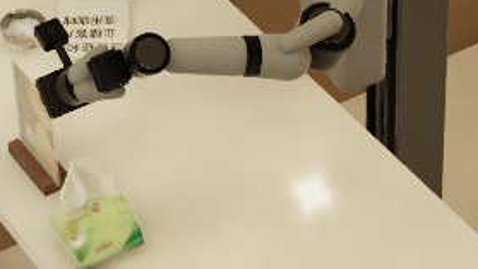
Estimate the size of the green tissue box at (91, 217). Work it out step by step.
Real span ≈ 15.9 cm
Edges: (70, 165), (108, 258)
Span in the image = √((108 - 70)² + (258 - 165)²) = 100 px
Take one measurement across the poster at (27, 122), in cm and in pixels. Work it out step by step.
Real span ≈ 23.1 cm
Edges: (11, 60), (46, 195)
Span in the image = √((46 - 11)² + (195 - 60)²) = 139 px
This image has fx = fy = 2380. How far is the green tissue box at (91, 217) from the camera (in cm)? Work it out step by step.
Depth = focal length × real span / span in the image = 2380 × 15.9 / 100 = 378.4 cm
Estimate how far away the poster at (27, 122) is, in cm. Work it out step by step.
Depth = focal length × real span / span in the image = 2380 × 23.1 / 139 = 395.5 cm
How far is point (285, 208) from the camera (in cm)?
383.4
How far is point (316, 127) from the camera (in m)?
3.980
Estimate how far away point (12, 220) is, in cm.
386.5
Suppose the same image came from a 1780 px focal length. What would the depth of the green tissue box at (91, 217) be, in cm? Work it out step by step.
Depth = focal length × real span / span in the image = 1780 × 15.9 / 100 = 283.0 cm
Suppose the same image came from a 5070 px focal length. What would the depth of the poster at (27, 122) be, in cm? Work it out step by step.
Depth = focal length × real span / span in the image = 5070 × 23.1 / 139 = 842.6 cm
